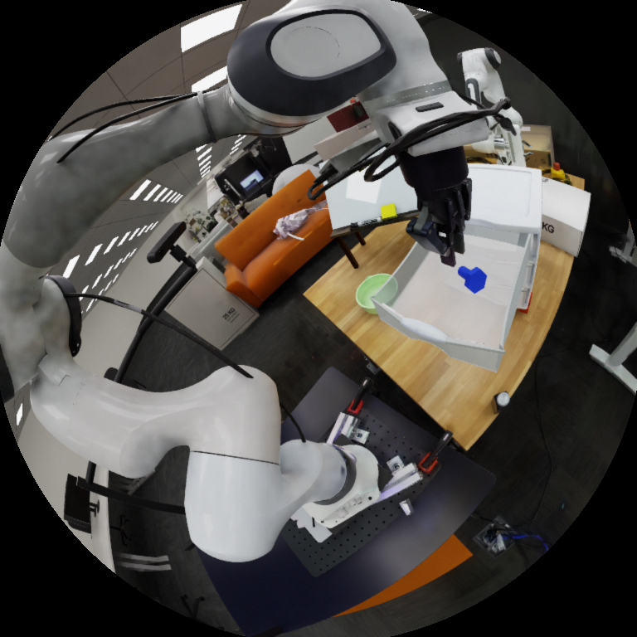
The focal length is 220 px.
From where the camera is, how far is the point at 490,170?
401 mm

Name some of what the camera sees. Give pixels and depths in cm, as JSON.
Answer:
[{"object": "dark brown small stand", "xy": [353, 261], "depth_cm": 92.8}]

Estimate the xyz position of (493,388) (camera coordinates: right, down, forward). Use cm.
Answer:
(42.2, 16.9, 41.0)

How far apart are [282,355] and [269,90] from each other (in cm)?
199.0

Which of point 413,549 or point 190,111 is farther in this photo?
point 413,549

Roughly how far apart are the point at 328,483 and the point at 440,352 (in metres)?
0.451

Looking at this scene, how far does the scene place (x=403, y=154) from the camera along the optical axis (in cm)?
16.0

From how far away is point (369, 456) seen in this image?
41.9cm

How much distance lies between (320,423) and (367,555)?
0.412 m

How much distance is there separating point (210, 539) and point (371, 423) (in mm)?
480

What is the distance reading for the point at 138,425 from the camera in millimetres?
152

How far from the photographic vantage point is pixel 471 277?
329 millimetres

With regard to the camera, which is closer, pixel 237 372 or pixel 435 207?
pixel 435 207

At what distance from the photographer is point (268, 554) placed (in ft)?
1.301

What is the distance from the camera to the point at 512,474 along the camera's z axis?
0.600 m

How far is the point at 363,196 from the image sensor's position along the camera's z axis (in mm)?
722

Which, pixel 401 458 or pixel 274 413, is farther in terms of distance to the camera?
pixel 401 458

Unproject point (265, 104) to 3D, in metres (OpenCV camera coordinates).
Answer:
(-0.032, -0.130, 0.090)
